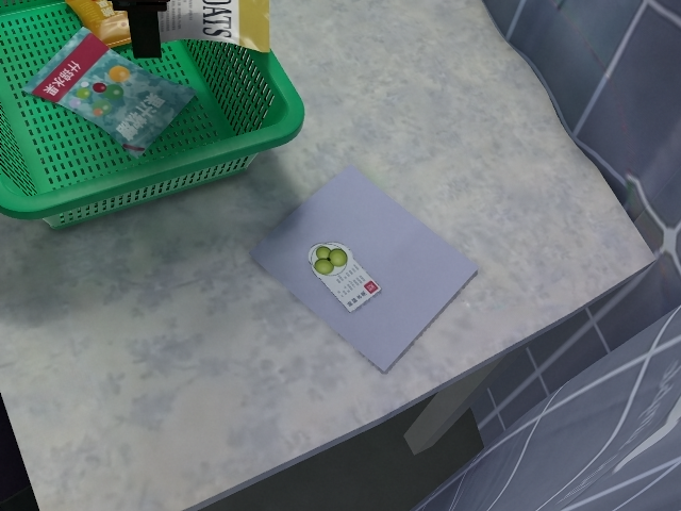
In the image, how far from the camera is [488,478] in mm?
643

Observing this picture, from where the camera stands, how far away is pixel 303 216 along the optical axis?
688 mm

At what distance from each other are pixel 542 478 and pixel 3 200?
0.43m

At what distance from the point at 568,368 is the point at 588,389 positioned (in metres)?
0.43

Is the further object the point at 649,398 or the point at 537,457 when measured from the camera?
the point at 537,457

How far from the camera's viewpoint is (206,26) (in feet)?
2.04

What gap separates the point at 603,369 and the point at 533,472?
0.09 metres

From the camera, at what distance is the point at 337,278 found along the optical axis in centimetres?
66.5

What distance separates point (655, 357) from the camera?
1.481ft

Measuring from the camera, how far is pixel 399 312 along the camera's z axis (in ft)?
2.16

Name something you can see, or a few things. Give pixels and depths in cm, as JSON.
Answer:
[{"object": "white sticker", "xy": [331, 274], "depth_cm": 66.6}, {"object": "colorful snack packet", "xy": [131, 115], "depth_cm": 70.5}, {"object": "lavender sheet", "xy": [431, 268], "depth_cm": 68.6}, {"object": "green plastic bin", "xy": [287, 110], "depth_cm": 62.7}]

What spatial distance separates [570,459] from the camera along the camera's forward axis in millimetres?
475

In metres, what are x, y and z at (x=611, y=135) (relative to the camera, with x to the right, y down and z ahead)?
(0.269, -0.119, 0.740)

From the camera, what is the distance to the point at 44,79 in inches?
28.12

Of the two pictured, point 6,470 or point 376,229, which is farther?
point 6,470

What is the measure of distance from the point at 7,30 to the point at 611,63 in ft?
1.93

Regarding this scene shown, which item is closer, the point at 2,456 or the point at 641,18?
the point at 641,18

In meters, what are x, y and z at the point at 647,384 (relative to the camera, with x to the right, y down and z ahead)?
(0.181, 0.076, 0.439)
